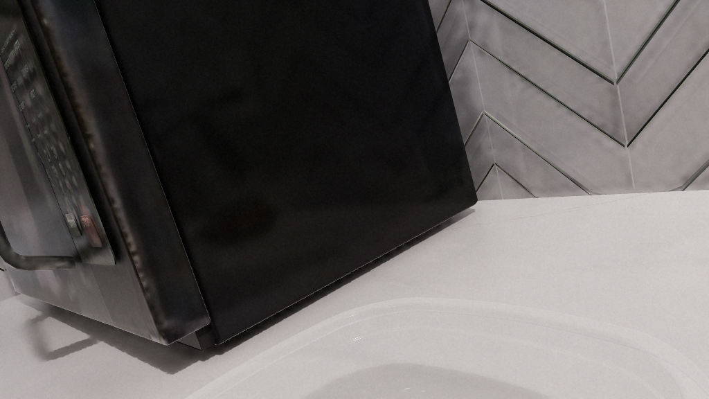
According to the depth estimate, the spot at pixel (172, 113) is 32.8 centimetres from the camera.
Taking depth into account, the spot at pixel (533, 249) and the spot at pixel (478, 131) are 23.2 centimetres apart.
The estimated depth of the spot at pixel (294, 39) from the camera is 40.0 centimetres.
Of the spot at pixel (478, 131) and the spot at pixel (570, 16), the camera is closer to the spot at pixel (570, 16).
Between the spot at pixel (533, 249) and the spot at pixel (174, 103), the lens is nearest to the spot at pixel (174, 103).
